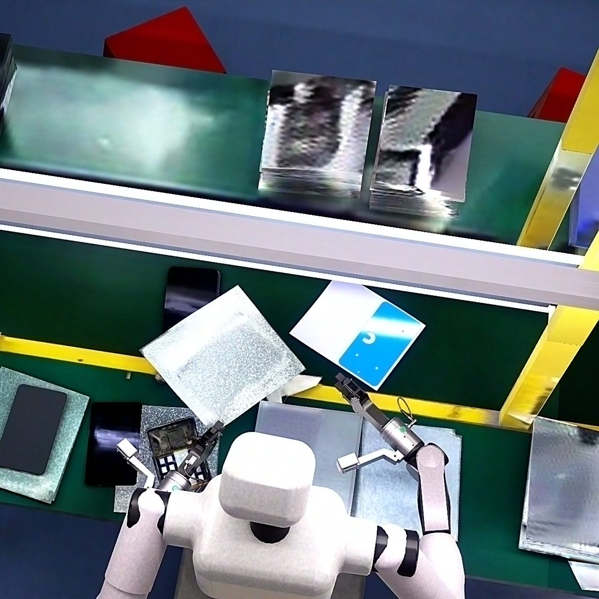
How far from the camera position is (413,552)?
2.162m

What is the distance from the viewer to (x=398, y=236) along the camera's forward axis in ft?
6.864

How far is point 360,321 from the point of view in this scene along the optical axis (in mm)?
2874

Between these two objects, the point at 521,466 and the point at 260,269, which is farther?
the point at 260,269

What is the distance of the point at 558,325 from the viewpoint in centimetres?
225.3

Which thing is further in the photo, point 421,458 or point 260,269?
point 260,269

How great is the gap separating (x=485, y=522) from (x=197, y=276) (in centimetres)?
88.2

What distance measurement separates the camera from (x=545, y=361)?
2.412 meters

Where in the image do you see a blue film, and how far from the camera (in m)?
(381, 357), 2.836 m

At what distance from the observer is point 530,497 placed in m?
2.613

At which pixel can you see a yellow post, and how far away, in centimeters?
[527,391], 256.6 centimeters

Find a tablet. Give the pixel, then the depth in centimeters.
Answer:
(44, 417), 271.4 centimeters

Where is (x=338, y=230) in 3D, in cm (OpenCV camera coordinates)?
(6.8, -12.0, 212.7)

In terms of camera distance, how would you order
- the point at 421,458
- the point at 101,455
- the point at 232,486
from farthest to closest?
the point at 101,455, the point at 421,458, the point at 232,486

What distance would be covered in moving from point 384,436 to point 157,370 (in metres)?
0.519

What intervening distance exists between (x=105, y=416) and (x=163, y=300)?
320 millimetres

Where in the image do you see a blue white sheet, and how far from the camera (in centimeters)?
[332, 332], 285.9 centimeters

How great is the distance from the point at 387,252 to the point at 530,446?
1.156 m

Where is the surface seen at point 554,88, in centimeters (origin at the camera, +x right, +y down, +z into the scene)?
(74.8, -61.8, 355.2)

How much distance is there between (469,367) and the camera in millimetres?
2840

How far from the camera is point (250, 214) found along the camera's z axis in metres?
2.099
